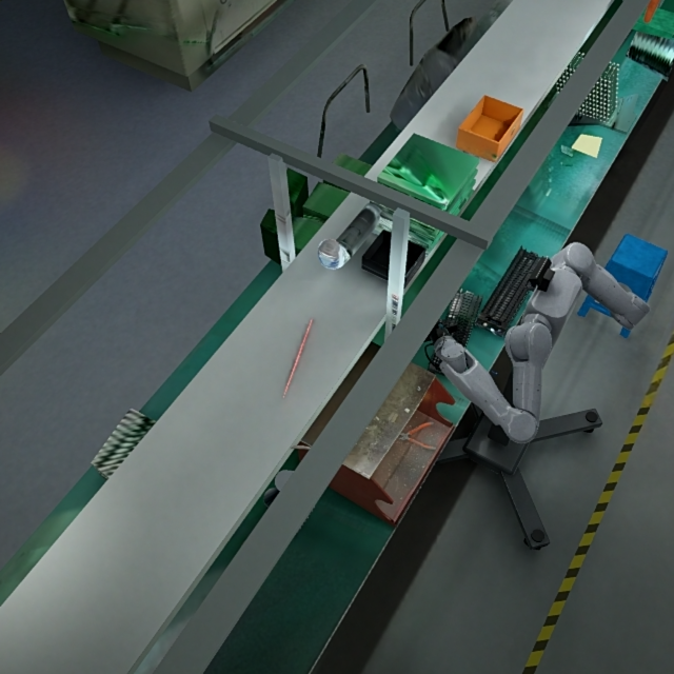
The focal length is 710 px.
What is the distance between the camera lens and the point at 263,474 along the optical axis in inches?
84.89

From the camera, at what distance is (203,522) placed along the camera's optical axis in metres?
2.077

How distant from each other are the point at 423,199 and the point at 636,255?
5.118 ft

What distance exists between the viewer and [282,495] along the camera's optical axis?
5.319ft

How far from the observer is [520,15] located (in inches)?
135.28

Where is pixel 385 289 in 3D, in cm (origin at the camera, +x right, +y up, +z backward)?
(17.4, 17.0, -253.6)

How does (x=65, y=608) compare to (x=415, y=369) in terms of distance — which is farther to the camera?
(x=415, y=369)

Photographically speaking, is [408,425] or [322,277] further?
[408,425]

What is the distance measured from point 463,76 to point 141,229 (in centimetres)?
180.1

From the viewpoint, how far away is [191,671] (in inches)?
55.97

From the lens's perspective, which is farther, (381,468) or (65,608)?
(381,468)

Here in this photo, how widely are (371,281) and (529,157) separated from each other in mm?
686

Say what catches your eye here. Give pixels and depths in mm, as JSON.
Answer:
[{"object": "blue plastic stool", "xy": [634, 253], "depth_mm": 3567}, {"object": "black rack", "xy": [503, 312], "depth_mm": 2985}, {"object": "orange storage box", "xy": [489, 144], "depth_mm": 2822}]

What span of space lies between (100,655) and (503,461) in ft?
6.549

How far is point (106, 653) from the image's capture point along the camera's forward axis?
1.886 meters

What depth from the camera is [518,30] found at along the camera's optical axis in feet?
11.059

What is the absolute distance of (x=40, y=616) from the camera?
1940 mm

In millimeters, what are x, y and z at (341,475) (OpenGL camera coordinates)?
(16, -477, -2456)
